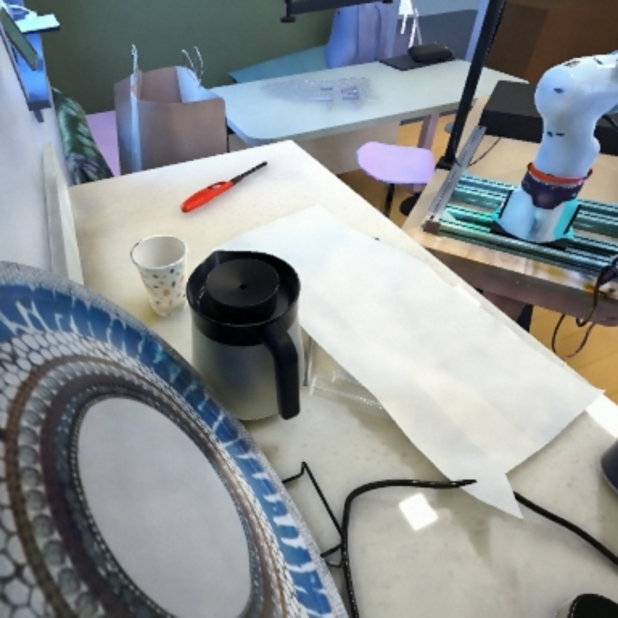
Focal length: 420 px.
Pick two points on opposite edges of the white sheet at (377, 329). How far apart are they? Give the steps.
Real span: about 59.0 cm
Edges: (241, 233), (543, 446)
Span in pixels = sqrt((543 - 241)^2 + (446 - 233)^2) = 370 px
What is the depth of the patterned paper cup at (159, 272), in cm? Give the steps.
Real span: about 13.1 cm
Edges: (159, 234), (159, 315)
Span in pixels = 315 - 234 = 81 px
Distance = focal length * real span / span in pixels = 420 * 13.1 / 81 = 67.9 cm
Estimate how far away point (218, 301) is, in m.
0.455
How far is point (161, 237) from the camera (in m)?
0.672
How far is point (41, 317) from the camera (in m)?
0.322
